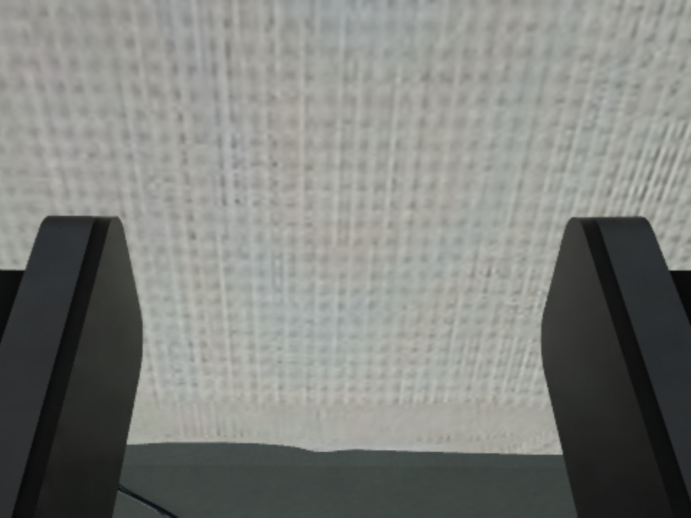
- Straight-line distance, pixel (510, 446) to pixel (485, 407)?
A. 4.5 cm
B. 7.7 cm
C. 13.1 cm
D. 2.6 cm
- A
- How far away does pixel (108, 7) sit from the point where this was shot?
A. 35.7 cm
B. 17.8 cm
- A
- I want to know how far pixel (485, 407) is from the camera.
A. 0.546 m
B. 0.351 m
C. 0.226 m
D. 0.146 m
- A
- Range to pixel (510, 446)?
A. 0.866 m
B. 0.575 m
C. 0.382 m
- B
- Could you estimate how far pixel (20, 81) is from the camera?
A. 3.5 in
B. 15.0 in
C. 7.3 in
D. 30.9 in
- B
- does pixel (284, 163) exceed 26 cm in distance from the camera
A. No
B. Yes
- B
